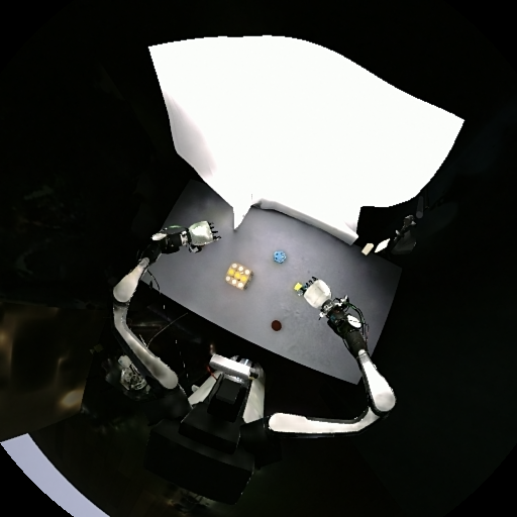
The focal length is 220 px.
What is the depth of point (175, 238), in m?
0.778
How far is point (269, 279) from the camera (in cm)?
95.9
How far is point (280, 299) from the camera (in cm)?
93.6
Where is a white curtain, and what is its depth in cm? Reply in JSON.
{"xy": [327, 218], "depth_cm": 84.2}
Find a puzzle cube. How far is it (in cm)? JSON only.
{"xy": [243, 276], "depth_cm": 88.0}
